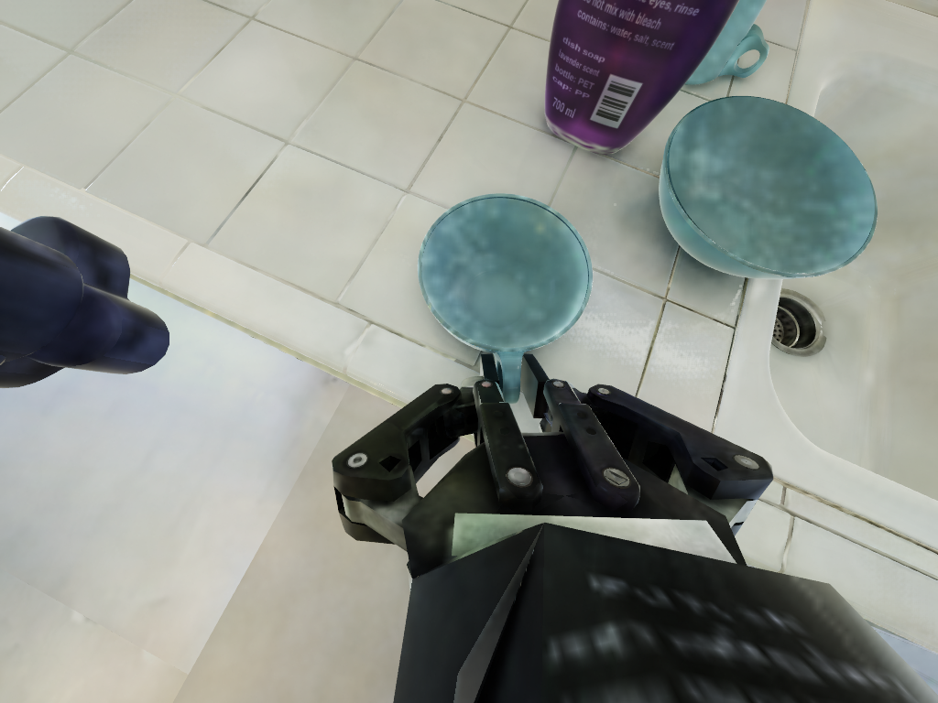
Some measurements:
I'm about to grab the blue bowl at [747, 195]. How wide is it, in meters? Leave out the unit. 0.151
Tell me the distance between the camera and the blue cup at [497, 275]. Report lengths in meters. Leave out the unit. 0.206
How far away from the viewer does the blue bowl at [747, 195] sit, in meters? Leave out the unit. 0.228
